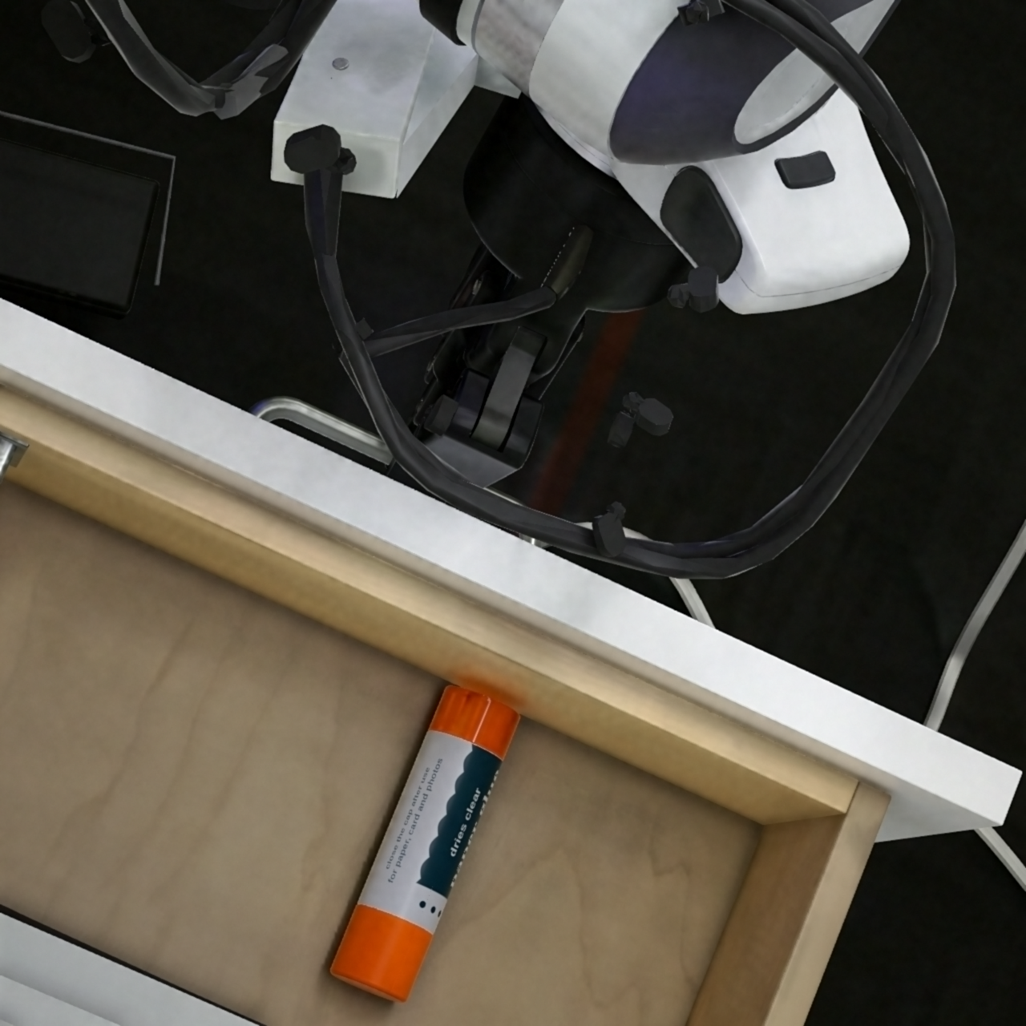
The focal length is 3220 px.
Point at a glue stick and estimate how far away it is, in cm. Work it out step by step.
Pixel: (462, 780)
Edge pixels: (396, 916), (486, 695)
Size in pixels = √((486 - 396)² + (916 - 695)²) = 239 px
True size ≈ 7.8 cm
Depth = focal length × true size / size in pixels = 3220 × 7.8 / 239 = 105.1 cm
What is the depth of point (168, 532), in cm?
103.5
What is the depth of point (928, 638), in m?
1.888
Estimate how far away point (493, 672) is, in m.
1.039
